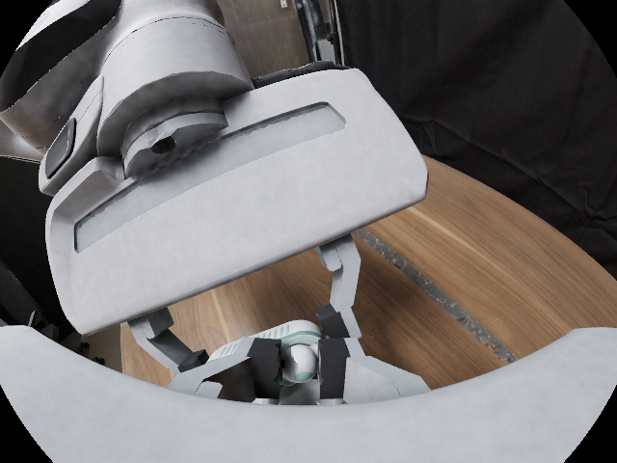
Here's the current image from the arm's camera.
**What distance is the spot at pixel x=277, y=149 from the camera at? Answer in a sentence.**
Looking through the camera, the spot at pixel x=277, y=149 is about 8.9 centimetres away.

**4 centimetres — is the spot at pixel x=173, y=125 closer than that to the camera? True or false?**
False.

**Out of the spot at pixel x=346, y=294 and the spot at pixel x=542, y=108, which one is the farther away? Answer in a sentence.**
Seen from the camera, of the spot at pixel x=346, y=294 and the spot at pixel x=542, y=108 the further one is the spot at pixel x=542, y=108.

**How far away from the viewer does the spot at pixel x=514, y=74 sit? Answer in a sentence.**
In camera coordinates, the spot at pixel x=514, y=74 has a depth of 23.2 centimetres.

**For this image, determine the depth of the spot at pixel x=495, y=68. Answer in a sentence.**
The estimated depth of the spot at pixel x=495, y=68 from the camera is 26.2 centimetres.

**What distance is there between the spot at pixel x=346, y=294 and the spot at pixel x=495, y=68? Answer in a sentence.**
Measured point to point, the spot at pixel x=346, y=294 and the spot at pixel x=495, y=68 are 48.4 centimetres apart.

**How distant is the spot at pixel x=277, y=149 from the spot at pixel x=514, y=74? Answer in a sentence.**
A straight line from the spot at pixel x=514, y=74 to the spot at pixel x=277, y=149 would be 46.0 centimetres long.

